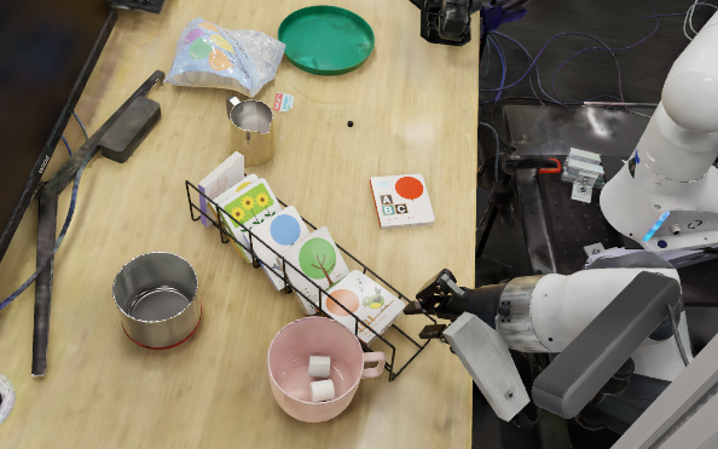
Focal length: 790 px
- i need the depth for the white abc book located at column 405, row 199
(Unit: centimetres)
- 130 cm
- Is the silver metal pot located at column 151, row 298 nearer than 80 cm to the camera or not? True or false?
- false
- The metal pitcher located at column 258, row 113 — depth in centimetres?
- 132 cm
- Taking depth into account, what's the distance between the metal pitcher located at column 258, row 113 and the blue plastic bag located at column 247, row 58 in centimetres?
- 13 cm
- Check if the green plate located at column 336, row 36 is closer to camera than point column 706, row 148. True or false?
- false
- Can you tell me which is farther away, the pink mug located at column 346, row 352 or the blue plastic bag located at column 247, row 58?
- the blue plastic bag
